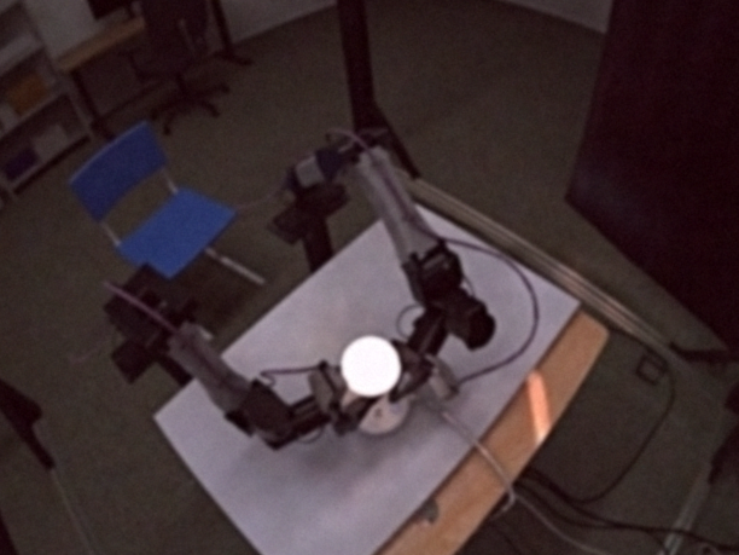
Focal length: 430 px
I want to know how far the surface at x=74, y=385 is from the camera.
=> Around 1535 mm.
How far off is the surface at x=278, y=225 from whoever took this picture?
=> Roughly 1029 mm from the viewpoint.
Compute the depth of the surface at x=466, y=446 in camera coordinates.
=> 709 mm or so.
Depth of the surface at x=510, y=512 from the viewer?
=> Close to 1147 mm.
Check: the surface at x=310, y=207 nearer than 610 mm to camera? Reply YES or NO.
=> NO.
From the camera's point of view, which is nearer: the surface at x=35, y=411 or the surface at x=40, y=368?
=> The surface at x=35, y=411, it seems.
